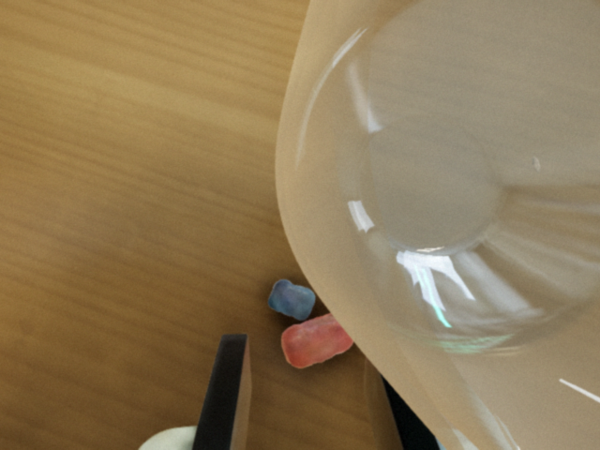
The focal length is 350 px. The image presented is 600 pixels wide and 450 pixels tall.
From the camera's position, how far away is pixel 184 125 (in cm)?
12.4

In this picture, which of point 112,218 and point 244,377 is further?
point 112,218

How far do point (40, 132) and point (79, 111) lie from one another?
0.055 ft

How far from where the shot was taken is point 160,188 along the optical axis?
0.412 feet

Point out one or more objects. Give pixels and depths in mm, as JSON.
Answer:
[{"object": "blue jelly sweet", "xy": [300, 299], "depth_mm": 118}, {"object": "red jelly sweet", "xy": [305, 338], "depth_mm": 108}]

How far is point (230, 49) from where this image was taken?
0.121m

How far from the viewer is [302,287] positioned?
0.121 m

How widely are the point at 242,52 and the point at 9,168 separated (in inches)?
3.76

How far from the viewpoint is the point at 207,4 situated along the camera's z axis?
0.397ft

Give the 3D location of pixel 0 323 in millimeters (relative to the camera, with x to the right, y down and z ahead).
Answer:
(-114, 38, 132)

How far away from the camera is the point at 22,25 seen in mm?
125

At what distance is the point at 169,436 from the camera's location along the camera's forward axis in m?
0.070

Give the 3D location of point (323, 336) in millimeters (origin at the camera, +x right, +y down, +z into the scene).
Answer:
(7, 35, 111)

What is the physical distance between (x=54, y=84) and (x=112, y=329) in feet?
0.299

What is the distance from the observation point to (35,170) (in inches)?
5.02

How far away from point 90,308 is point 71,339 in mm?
14

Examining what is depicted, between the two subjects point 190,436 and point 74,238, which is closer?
point 190,436
